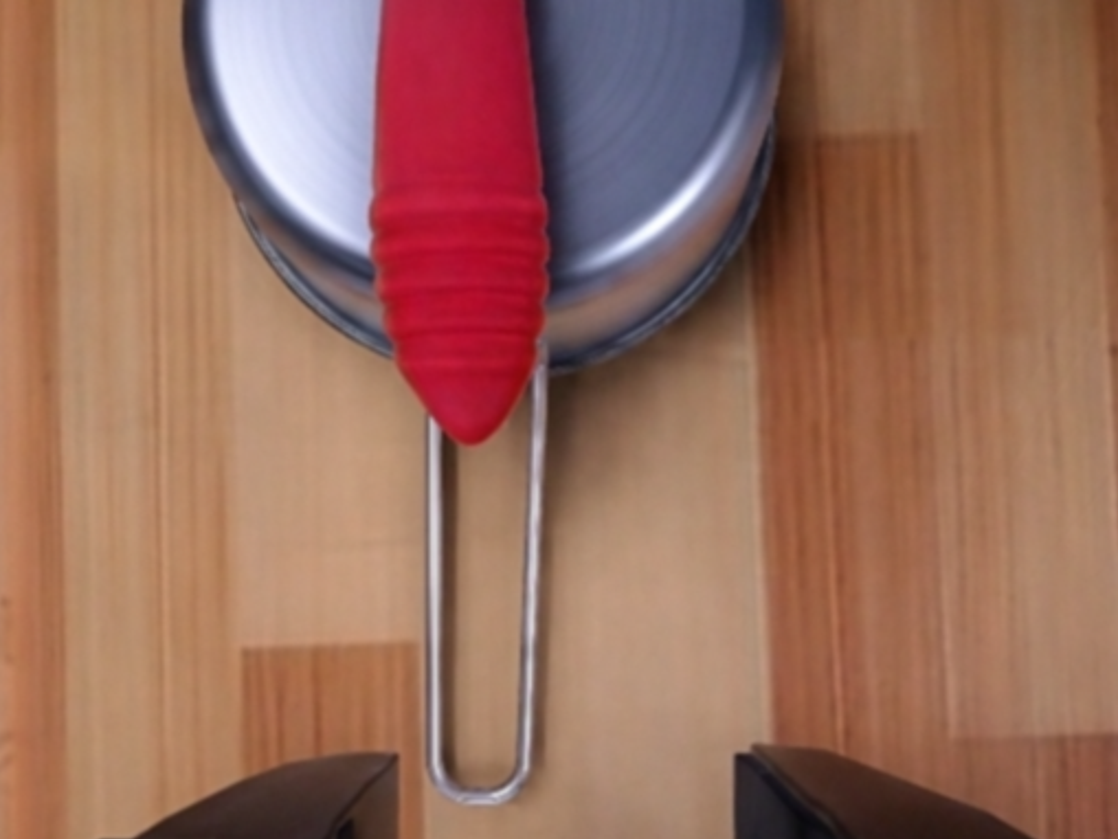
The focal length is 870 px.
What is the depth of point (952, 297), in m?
0.15
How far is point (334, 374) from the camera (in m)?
0.15
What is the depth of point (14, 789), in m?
0.15
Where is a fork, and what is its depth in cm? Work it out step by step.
Pixel: (451, 5)
Opposite edges: (373, 150), (538, 150)
Size in the image = 538 - 373 = 165 px
Real size ≈ 2.1 cm
Depth = focal length × real size / size in the image = 870 × 2.1 / 165 = 11.1 cm
